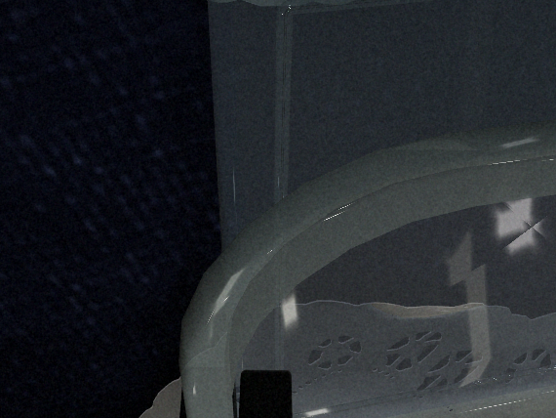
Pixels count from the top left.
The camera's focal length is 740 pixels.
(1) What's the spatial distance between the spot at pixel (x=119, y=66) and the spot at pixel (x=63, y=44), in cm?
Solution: They're about 0.8 cm apart.
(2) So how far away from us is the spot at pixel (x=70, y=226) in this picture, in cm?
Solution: I'd estimate 12.5 cm.
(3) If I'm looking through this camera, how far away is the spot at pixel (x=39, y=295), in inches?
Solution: Estimated at 5.2 in.
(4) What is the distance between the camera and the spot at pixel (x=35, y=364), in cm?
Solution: Roughly 14.1 cm.
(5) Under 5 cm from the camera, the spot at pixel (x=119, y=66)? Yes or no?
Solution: No
